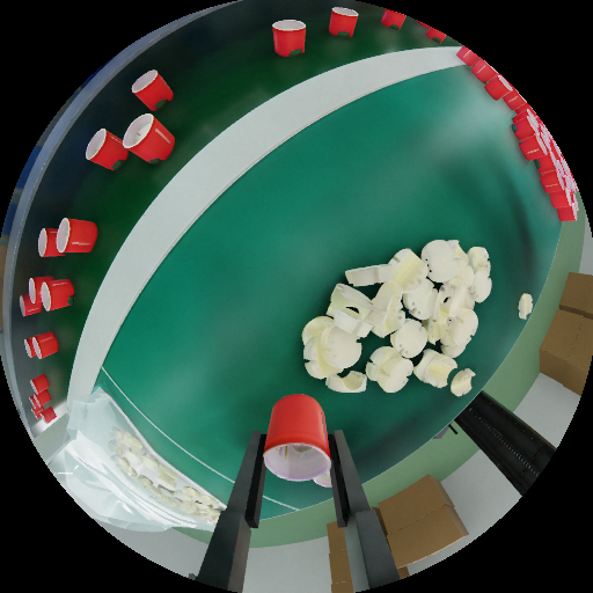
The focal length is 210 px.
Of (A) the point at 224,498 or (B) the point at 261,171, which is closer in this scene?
(B) the point at 261,171

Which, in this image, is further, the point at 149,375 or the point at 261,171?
the point at 149,375

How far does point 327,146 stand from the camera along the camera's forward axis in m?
0.115

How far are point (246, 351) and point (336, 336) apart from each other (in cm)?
6.1

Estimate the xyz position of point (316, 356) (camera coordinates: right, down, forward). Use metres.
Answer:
(0.012, 0.034, 0.116)

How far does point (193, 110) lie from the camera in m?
0.112

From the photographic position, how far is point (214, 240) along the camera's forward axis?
0.407 ft

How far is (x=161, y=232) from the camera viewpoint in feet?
0.393

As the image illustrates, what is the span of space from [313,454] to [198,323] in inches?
4.28

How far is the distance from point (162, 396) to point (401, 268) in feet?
0.703

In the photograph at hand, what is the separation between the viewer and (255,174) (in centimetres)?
11.8

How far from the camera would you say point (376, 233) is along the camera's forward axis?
12.4cm

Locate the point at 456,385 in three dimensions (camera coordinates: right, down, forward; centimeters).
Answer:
(15.0, 8.3, 14.1)

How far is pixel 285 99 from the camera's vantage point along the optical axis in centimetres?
10.6

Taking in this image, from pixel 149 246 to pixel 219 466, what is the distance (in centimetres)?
21.7

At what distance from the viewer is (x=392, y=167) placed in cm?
11.7
